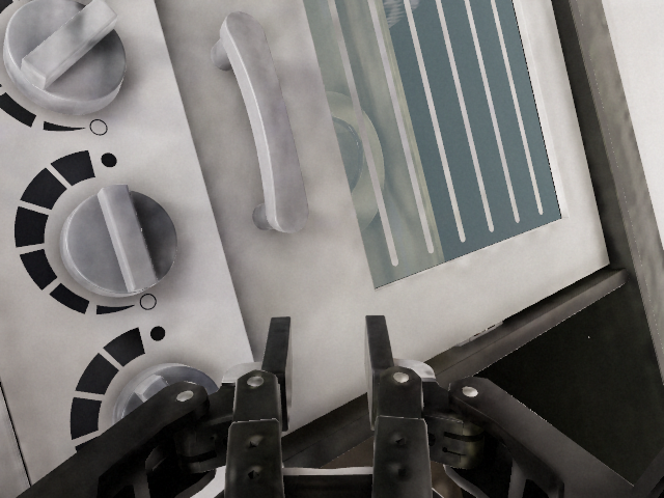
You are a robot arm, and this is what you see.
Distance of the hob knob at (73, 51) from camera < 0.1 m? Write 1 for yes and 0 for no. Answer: 0
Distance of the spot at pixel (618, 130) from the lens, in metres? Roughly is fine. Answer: 0.45 m
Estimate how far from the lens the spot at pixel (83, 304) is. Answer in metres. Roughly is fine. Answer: 0.19 m
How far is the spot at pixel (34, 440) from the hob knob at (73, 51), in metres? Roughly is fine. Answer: 0.14 m
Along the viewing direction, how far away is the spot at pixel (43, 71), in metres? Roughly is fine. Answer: 0.17 m
